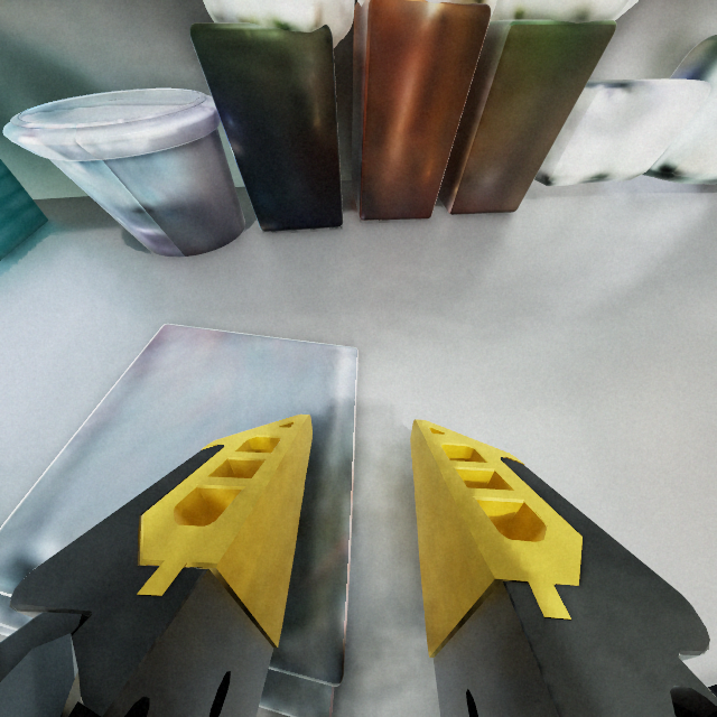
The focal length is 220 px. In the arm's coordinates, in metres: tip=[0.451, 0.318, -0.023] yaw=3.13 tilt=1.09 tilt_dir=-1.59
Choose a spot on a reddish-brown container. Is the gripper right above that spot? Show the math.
Reddish-brown container: at (436, 57)
Where the gripper would land: (360, 438)
Offset right in the image ≈ 0.043 m
Offset up in the image ≈ 0.251 m
Image right, in the arm's axes = (cos(yaw), sin(yaw)) = (cos(3.13), sin(3.13)) = (-1.000, 0.012)
Image up, in the arm's axes = (-sin(yaw), cos(yaw)) = (-0.012, -1.000)
Move = offset right × image right + offset up × image up = 0.043 × (-1.000, 0.012) + 0.251 × (-0.012, -1.000) = (-0.046, -0.250) m
New position = tip + move = (0.451, 0.318) + (-0.046, -0.250) = (0.405, 0.068) m
Distance to move = √((-0.046)² + (-0.250)²) = 0.254 m
Lined up (within 0.02 m)? 0.254 ≥ 0.02, so no
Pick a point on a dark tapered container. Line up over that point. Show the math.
Dark tapered container: at (294, 102)
Where the gripper would land: (360, 438)
Offset right in the image ≈ -0.062 m
Offset up in the image ≈ 0.220 m
Image right, in the arm's axes = (cos(yaw), sin(yaw)) = (cos(3.13), sin(3.13)) = (-1.000, 0.012)
Image up, in the arm's axes = (-sin(yaw), cos(yaw)) = (-0.012, -1.000)
Move = offset right × image right + offset up × image up = -0.062 × (-1.000, 0.012) + 0.220 × (-0.012, -1.000) = (0.059, -0.221) m
New position = tip + move = (0.451, 0.318) + (0.059, -0.221) = (0.510, 0.097) m
Distance to move = √(0.059² + (-0.221)²) = 0.229 m
Lined up before the move (within 0.02 m)? 0.229 ≥ 0.02, so no
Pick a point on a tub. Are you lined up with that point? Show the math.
Tub: at (90, 139)
Where the gripper would land: (360, 438)
Offset right in the image ≈ -0.171 m
Offset up in the image ≈ 0.145 m
Image right, in the arm's axes = (cos(yaw), sin(yaw)) = (cos(3.13), sin(3.13)) = (-1.000, 0.012)
Image up, in the arm's axes = (-sin(yaw), cos(yaw)) = (-0.012, -1.000)
Move = offset right × image right + offset up × image up = -0.171 × (-1.000, 0.012) + 0.145 × (-0.012, -1.000) = (0.169, -0.147) m
New position = tip + move = (0.451, 0.318) + (0.169, -0.147) = (0.620, 0.171) m
Distance to move = √(0.169² + (-0.147)²) = 0.224 m
Lined up (within 0.02 m)? 0.224 ≥ 0.02, so no
